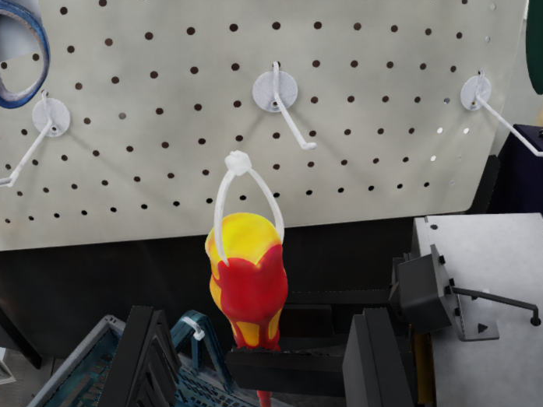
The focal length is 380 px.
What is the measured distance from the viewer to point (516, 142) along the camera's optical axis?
3.796 feet

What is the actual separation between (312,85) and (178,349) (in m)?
0.215

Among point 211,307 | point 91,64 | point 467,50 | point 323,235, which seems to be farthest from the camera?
point 211,307

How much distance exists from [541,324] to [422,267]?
2.68 inches

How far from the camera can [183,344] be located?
0.261m

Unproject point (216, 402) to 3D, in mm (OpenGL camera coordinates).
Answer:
(-62, -222, -384)

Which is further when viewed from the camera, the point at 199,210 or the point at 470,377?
the point at 199,210

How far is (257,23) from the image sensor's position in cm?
24.0

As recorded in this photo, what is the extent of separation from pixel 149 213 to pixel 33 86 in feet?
0.572

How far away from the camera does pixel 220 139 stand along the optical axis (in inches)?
11.48

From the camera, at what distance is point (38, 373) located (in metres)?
0.473

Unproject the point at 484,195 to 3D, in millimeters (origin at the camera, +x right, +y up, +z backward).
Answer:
(262, 12, -419)

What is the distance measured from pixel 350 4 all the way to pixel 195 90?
0.125m

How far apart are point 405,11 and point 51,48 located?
25.4 centimetres

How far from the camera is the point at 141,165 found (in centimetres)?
29.6

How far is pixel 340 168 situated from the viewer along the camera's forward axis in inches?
12.69

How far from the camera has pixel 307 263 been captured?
433mm

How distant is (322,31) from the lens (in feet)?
0.816

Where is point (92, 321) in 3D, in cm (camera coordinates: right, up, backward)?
(-23.5, -15.1, -44.6)

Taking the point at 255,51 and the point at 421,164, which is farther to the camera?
the point at 421,164

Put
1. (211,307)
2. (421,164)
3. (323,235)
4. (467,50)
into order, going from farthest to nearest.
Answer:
(211,307), (323,235), (421,164), (467,50)

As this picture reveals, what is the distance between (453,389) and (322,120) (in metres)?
0.219

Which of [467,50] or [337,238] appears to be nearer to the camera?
[467,50]
